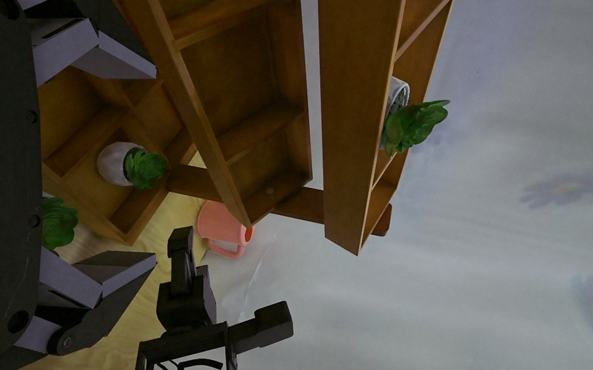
(1) How far should you strafe to line up with the point at (113,191)?
(a) left: 22.0 cm (b) right: 22.0 cm
Solution: (a) left: 22.0 cm
(2) How far should you strafe to line up with the green succulent @ (145,168)?
(a) right: 15.3 cm (b) left: 15.3 cm
Solution: (b) left: 15.3 cm
(3) How far should you strafe to line up with the point at (58,143)?
(a) left: 22.6 cm (b) right: 22.6 cm
Solution: (a) left: 22.6 cm
(4) How far should you strafe to line up with the point at (79,161)?
(a) right: 18.6 cm (b) left: 18.6 cm
Solution: (b) left: 18.6 cm
(5) Tool tip moves 30 cm along its heading. Still short of the point at (58,143) afterwards?
(a) No (b) Yes
Solution: (a) No
